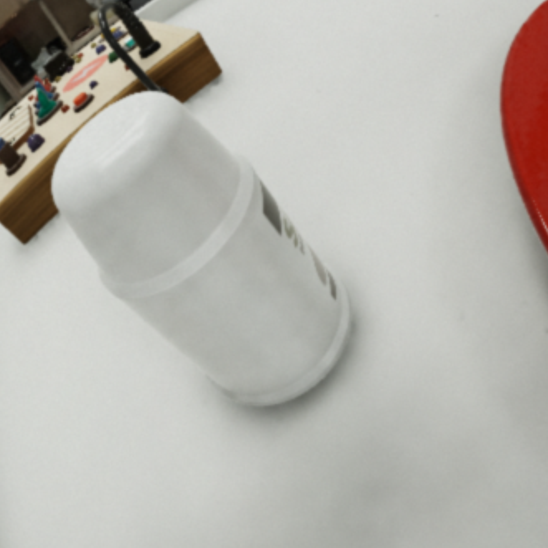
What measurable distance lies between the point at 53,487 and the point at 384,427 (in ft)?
0.356

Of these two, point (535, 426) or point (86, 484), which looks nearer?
point (535, 426)

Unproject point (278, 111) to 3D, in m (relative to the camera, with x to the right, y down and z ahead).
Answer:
(0.001, -0.070, 0.191)

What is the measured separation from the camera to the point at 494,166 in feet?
0.402

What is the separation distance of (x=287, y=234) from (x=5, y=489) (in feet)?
0.469

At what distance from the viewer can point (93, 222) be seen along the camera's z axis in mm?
72

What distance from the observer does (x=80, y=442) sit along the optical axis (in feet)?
0.444

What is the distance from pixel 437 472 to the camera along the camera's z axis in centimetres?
8.6

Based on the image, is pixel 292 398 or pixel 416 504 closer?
pixel 416 504

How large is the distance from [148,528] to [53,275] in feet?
0.429

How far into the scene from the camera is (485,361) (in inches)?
3.69

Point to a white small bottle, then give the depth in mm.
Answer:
[151,216], 72 mm

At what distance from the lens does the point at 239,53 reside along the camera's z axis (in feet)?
0.825

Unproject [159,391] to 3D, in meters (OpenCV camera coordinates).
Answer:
(-0.034, 0.035, 0.132)

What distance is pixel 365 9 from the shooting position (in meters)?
0.223

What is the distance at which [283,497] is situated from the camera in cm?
9.8

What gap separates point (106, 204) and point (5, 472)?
0.448 ft

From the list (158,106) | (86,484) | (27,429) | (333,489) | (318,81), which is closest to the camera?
(158,106)
